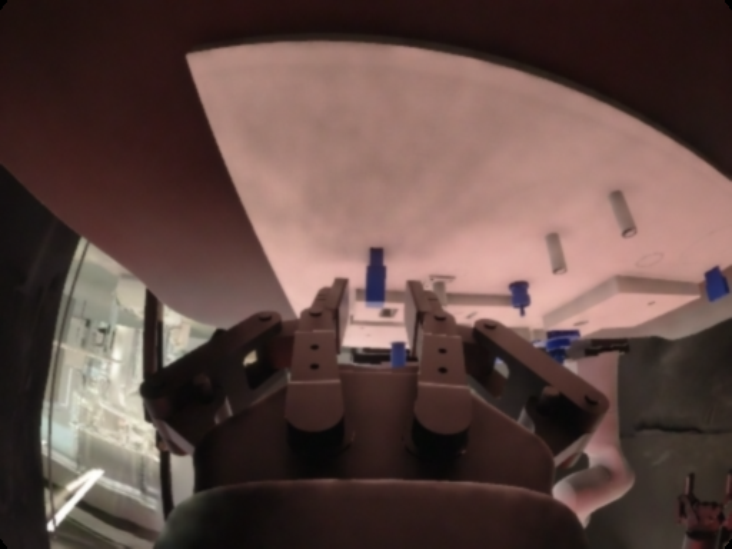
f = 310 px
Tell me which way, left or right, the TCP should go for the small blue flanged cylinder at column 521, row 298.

right

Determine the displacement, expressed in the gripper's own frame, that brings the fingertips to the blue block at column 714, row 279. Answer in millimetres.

right: 297 mm, then up: 11 mm, then forward: 7 mm

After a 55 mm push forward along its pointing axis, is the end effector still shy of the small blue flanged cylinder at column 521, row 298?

no

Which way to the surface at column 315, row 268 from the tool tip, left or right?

left

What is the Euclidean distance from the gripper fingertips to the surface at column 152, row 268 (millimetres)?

172 mm

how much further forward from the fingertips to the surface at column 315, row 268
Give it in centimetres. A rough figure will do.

3 cm

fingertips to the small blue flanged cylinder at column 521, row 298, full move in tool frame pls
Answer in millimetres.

right: 92 mm, then down: 11 mm, then forward: 29 mm

